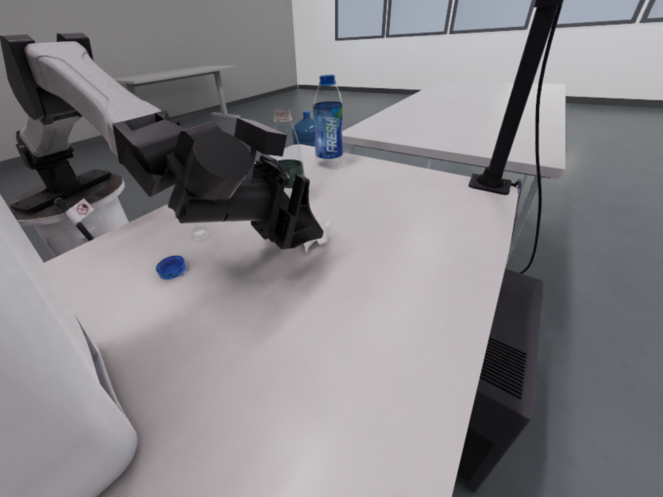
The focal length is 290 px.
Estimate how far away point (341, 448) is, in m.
0.236
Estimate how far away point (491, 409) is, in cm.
56.6
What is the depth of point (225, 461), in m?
0.234
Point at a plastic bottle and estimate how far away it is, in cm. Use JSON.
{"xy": [326, 110], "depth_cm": 64.5}
